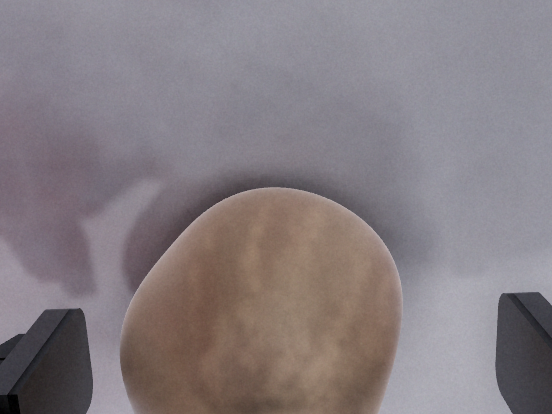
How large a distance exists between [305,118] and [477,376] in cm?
8.9

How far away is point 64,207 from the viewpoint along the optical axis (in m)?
0.15

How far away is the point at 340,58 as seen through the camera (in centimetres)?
13.7

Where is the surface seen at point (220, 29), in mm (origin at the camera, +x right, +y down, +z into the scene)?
(-11, -34, 133)

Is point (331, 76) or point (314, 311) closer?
point (314, 311)

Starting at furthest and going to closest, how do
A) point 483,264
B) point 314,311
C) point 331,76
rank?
point 483,264 > point 331,76 > point 314,311

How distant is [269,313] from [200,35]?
0.06 metres

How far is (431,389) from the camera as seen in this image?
7.38 inches

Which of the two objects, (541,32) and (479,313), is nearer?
(541,32)

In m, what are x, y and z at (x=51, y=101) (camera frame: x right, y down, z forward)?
(-0.045, -0.021, 0.140)

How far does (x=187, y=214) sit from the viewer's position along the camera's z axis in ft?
0.51

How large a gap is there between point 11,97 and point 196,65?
0.124 ft

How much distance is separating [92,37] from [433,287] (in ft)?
0.31

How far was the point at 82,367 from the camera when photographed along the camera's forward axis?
5.56 inches

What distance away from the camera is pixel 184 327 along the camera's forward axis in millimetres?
121

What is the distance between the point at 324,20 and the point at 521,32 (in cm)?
3.8

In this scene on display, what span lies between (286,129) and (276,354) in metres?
0.05

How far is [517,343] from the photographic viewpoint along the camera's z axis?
132 mm

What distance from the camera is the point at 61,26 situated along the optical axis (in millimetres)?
132

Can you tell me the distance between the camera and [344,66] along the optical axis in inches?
5.41

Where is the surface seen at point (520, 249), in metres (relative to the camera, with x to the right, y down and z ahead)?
(0.057, 0.010, 0.163)

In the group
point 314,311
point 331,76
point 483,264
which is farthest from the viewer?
point 483,264

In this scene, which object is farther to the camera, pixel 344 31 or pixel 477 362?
pixel 477 362
